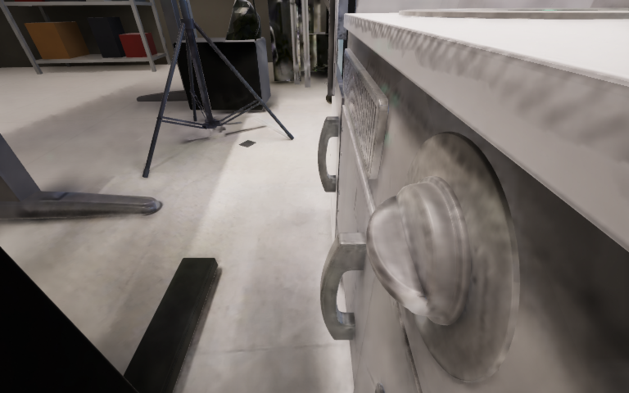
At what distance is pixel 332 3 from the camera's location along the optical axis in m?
0.275

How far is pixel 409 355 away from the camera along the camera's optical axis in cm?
9.1

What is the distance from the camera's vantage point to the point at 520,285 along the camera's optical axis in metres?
0.042

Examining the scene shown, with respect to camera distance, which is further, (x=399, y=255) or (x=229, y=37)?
(x=229, y=37)

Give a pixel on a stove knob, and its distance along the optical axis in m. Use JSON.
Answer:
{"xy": [411, 233], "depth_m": 0.066}

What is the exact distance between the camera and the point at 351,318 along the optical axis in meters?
0.236

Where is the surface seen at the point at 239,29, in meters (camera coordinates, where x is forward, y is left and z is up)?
(1.309, 0.365, 0.816)

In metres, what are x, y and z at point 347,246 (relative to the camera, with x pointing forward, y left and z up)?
(0.176, -0.022, -0.033)

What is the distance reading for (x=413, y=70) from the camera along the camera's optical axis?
74mm

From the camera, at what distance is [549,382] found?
3.7 cm

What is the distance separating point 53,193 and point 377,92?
3.050 ft

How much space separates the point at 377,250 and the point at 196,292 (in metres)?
0.497

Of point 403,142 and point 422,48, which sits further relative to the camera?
point 403,142

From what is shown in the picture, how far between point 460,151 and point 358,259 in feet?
0.446

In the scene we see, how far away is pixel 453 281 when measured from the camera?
0.056 metres

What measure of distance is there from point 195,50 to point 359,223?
3.277ft

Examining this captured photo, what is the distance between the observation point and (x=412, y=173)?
8.8 centimetres

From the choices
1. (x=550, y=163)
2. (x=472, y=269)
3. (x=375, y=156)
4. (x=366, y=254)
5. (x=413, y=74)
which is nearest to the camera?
(x=550, y=163)
